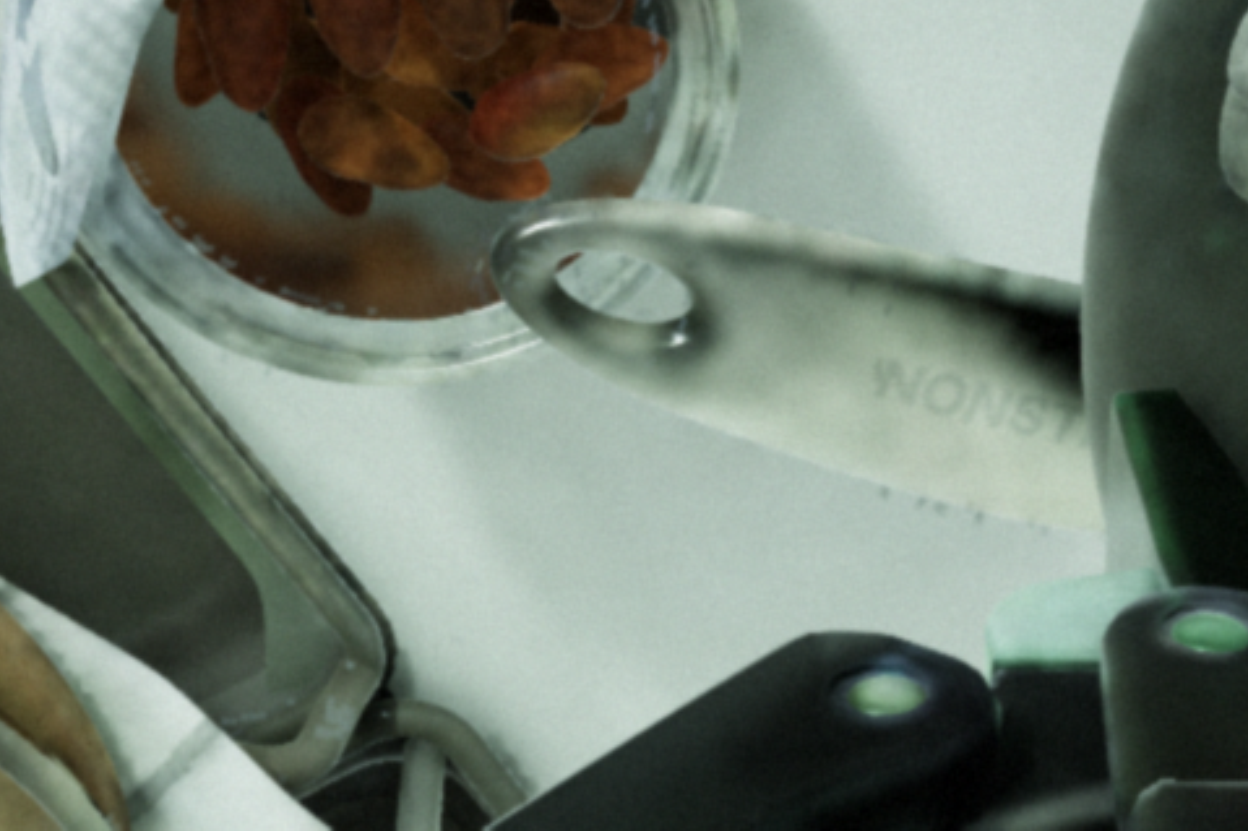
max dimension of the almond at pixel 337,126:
2 centimetres.
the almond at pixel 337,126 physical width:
1 centimetre.
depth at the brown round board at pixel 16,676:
32 centimetres.
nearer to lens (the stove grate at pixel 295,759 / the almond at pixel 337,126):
The almond.
